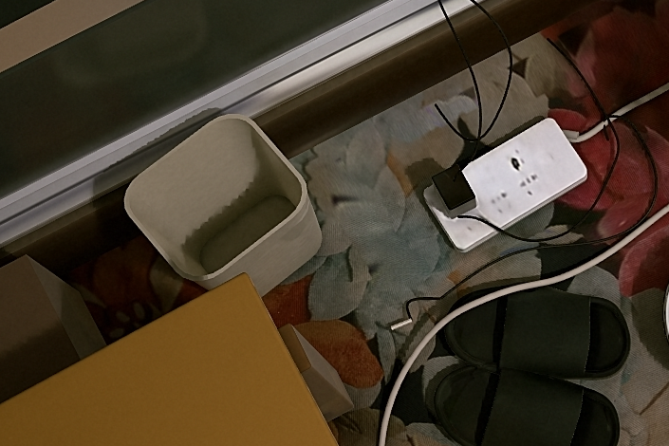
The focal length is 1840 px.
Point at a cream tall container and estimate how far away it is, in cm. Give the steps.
Location: (233, 196)
Edge pixels: (169, 263), (289, 162)
Span in the image = sqrt((289 - 169)**2 + (263 - 162)**2) = 157 px
Actual span ~ 17.0 cm
Distance = focal length * actual span / span in the image = 1840 * 17.0 / 157 = 199.2 cm
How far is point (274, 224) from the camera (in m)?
2.178
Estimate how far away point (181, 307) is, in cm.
180.2
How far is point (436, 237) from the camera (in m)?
2.172
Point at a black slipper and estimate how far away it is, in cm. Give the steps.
Location: (495, 418)
Edge pixels: (433, 395), (618, 440)
Span in the image = sqrt((618 - 433)**2 + (440 - 395)**2) = 190 px
Actual span ~ 21.6 cm
Distance = focal length * actual span / span in the image = 1840 * 21.6 / 190 = 209.2 cm
